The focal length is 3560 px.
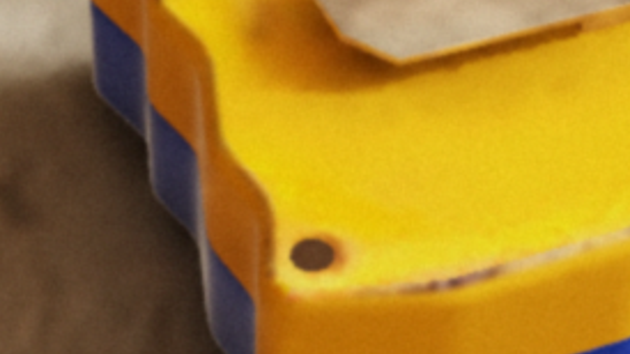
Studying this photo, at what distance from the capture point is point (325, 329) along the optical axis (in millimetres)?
356

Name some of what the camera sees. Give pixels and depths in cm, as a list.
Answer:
- yellow blue tape measure (447, 281): 35.6 cm

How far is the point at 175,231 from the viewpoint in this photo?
40.3 cm

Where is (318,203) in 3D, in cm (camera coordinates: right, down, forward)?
(0.0, 0.3, 36.3)

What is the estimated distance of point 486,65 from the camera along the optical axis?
37.8 cm

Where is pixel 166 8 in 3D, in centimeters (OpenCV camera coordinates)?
(-1.6, -1.8, 38.3)

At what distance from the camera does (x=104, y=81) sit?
0.413 meters

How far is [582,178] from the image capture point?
0.366 meters

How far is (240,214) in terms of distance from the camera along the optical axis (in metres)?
0.368

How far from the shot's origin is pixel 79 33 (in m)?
0.426

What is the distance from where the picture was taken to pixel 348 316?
1.165 feet

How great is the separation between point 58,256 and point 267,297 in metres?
0.051
